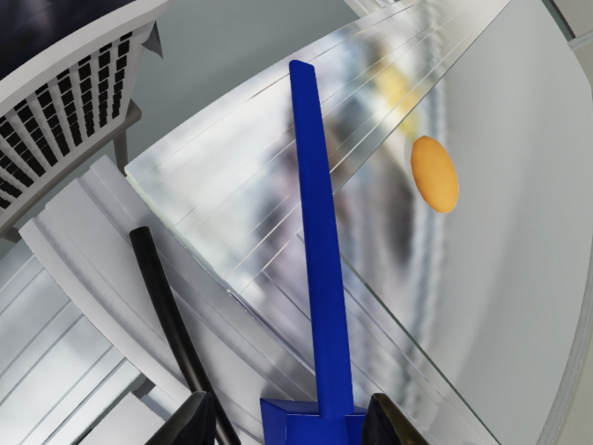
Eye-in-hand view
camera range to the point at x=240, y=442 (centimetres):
14.3
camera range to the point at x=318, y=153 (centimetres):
18.3
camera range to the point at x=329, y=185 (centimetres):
17.9
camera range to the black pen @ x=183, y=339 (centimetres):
14.0
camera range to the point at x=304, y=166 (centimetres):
17.6
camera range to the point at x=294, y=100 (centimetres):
19.3
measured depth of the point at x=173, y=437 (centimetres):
6.3
